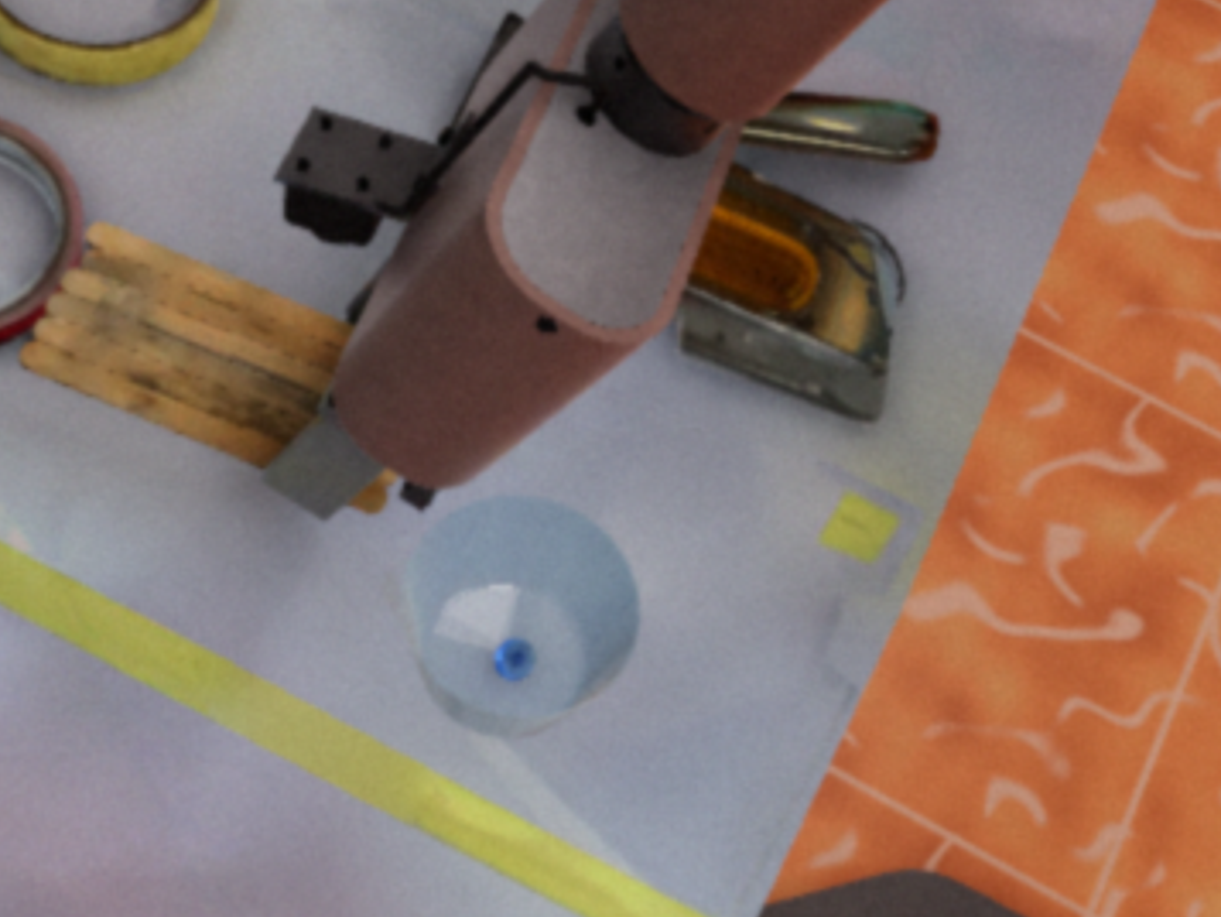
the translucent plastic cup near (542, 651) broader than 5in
no

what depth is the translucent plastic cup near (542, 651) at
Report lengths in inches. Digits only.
25.4

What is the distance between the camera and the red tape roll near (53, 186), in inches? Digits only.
27.1

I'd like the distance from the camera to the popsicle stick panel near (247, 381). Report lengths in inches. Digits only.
24.5

